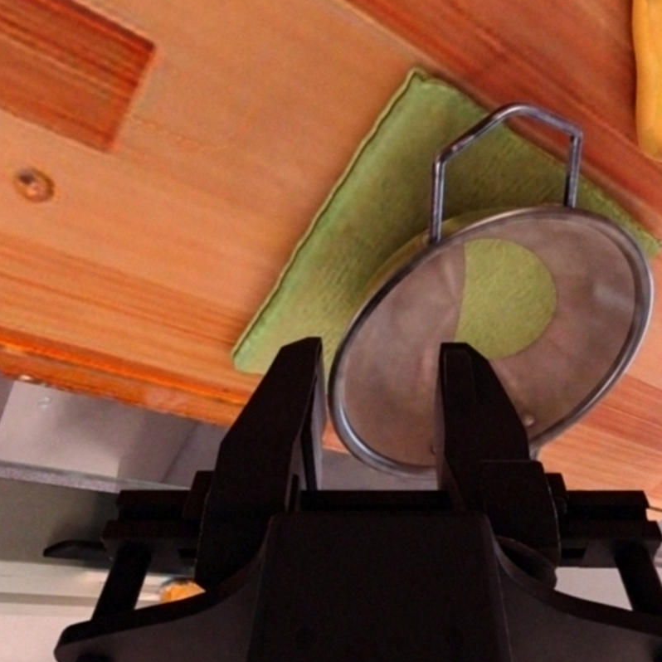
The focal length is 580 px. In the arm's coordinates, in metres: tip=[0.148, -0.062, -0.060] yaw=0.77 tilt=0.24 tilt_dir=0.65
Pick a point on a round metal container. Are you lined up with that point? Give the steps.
Round metal container: pixel (555, 371)
Where the gripper would land: (359, 314)
Error right in the image ≈ 0.064 m
Error up in the image ≈ -0.034 m
Image right, in the arm's axes = (cos(yaw), sin(yaw)) = (cos(0.77), sin(0.77)) = (0.718, 0.696)
Image up, in the arm's axes = (-sin(yaw), cos(yaw)) = (-0.696, 0.718)
Move = error right × image right + error up × image up = 0.064 × (0.718, 0.696) + (-0.034) × (-0.696, 0.718) = (0.070, 0.020) m
New position = tip + move = (0.148, -0.062) + (0.070, 0.020) = (0.218, -0.042) m
Length of the move = √(0.070² + 0.020²) = 0.073 m
Lined up (within 0.02 m)? 0.073 ≥ 0.02, so no
